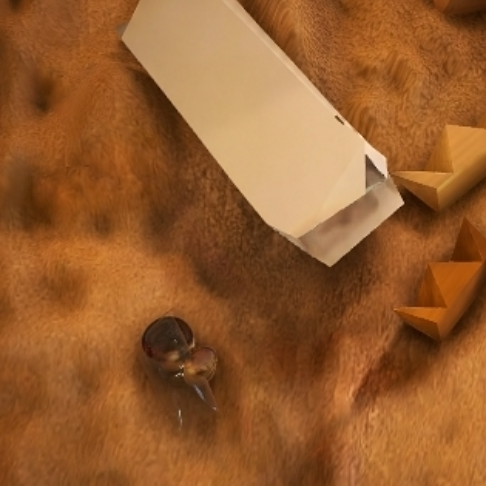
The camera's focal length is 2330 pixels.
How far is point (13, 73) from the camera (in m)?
1.132
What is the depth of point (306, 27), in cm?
112.5
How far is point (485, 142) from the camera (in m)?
1.083
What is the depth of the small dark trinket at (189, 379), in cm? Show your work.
Real size ≈ 5.0 cm
Endpoints: (158, 319), (208, 416)
Apparent size = √((208 − 158)² + (416 − 319)²) = 109 px
Depth = focal length × real size / apparent size = 2330 × 5.0 / 109 = 106.9 cm
